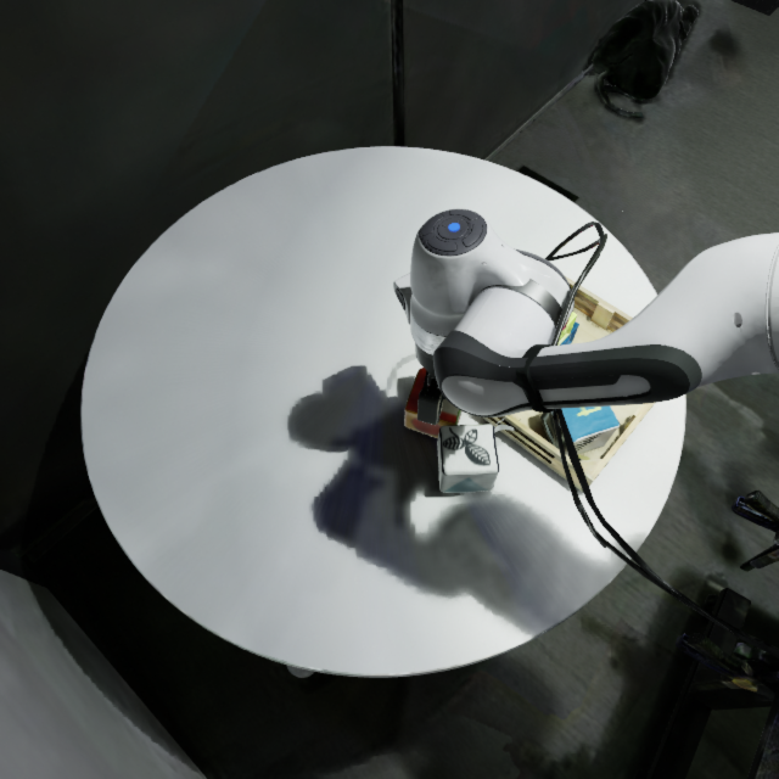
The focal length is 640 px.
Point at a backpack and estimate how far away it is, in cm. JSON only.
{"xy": [625, 113], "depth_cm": 243.5}
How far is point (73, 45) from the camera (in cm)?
100.3
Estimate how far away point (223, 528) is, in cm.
95.3
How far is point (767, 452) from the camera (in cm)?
178.0
